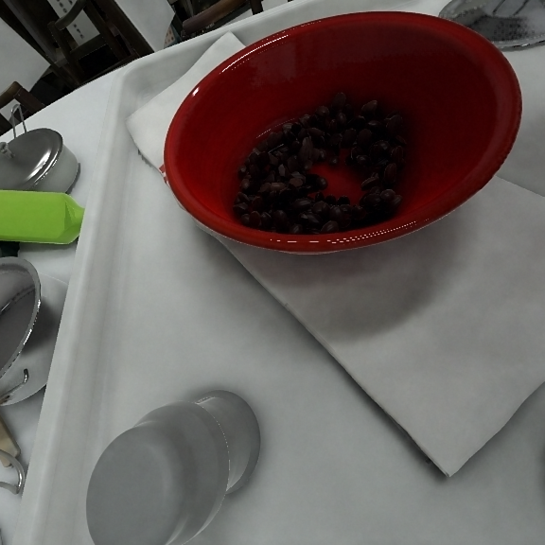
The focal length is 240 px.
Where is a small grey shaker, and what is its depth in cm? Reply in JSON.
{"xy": [154, 489], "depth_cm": 6.0}
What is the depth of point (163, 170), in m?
0.216
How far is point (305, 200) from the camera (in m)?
0.144
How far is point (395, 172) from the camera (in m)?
0.134
